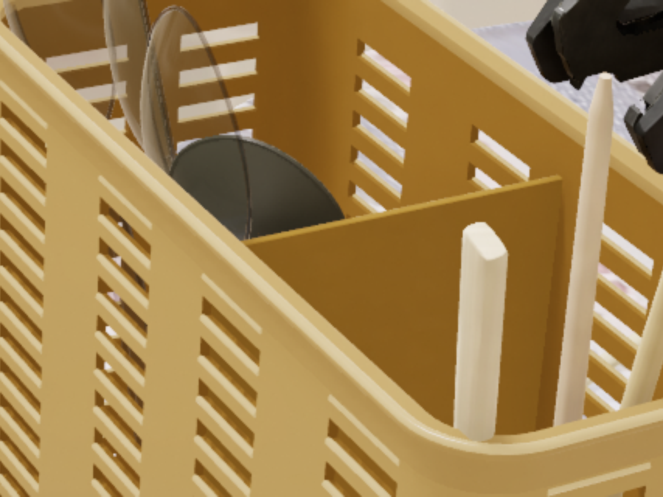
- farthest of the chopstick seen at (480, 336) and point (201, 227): point (201, 227)
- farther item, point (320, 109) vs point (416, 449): point (320, 109)
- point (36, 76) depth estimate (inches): 21.8
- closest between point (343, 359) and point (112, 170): point (343, 359)
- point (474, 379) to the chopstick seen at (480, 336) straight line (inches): 0.4
